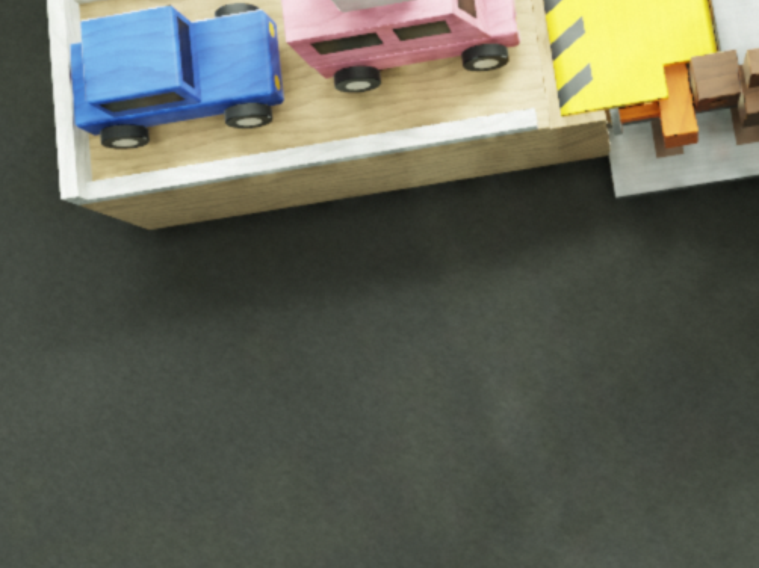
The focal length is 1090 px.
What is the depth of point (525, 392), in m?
0.391
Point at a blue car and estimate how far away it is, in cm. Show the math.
Position in the image: (167, 77)
Endpoints: (72, 89), (279, 55)
Span in the image = √((279 - 72)² + (89 - 55)²) = 210 px
Actual span ≈ 6.7 cm
Distance from the camera = focal length · actual span / span in the image = 1090 · 6.7 / 210 = 34.8 cm
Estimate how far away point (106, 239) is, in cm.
41.6
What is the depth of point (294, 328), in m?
0.403
